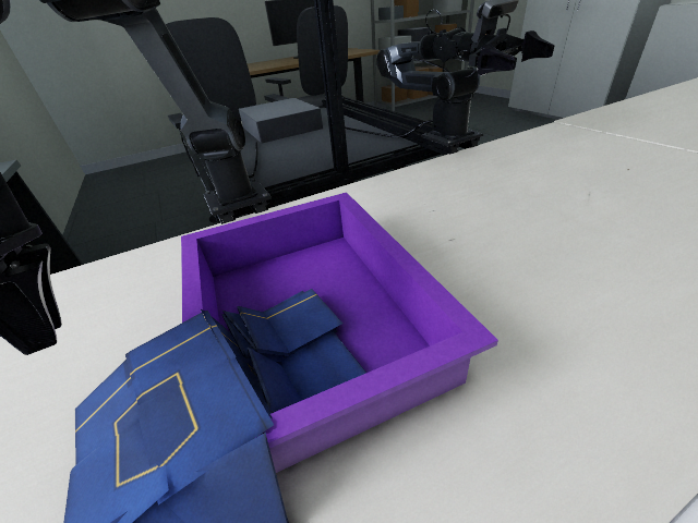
Taking depth into account, the surface at (23, 517) and the surface at (187, 77) are 56.5 cm apart.
The distance from the camera to the surface at (23, 517) is 29.5 cm.
The surface at (187, 77) has a depth from the camera of 52.7 cm.
